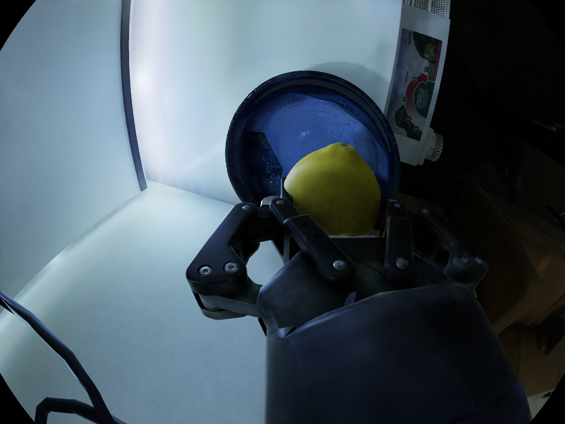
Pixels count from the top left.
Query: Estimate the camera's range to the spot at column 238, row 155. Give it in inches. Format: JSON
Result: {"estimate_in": 9.6}
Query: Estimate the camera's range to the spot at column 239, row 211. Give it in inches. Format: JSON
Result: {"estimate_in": 4.5}
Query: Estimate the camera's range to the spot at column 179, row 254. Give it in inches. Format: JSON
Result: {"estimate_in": 10.4}
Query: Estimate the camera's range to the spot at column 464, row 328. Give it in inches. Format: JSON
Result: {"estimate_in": 1.2}
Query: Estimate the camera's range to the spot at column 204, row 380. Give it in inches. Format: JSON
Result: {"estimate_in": 5.8}
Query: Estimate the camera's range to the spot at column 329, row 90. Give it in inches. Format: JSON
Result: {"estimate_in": 7.0}
